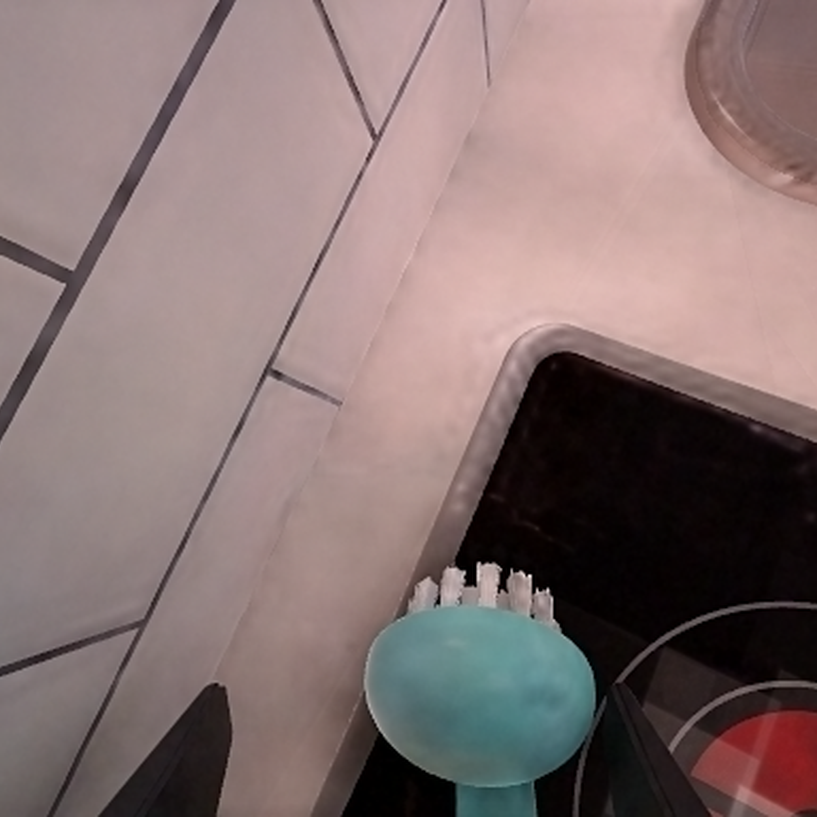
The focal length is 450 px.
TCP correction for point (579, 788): 3.2cm right and 3.0cm down
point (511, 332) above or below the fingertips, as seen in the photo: above
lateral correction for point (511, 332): right
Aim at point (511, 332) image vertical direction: up
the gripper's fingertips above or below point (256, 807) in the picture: above
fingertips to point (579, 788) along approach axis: 0.9cm
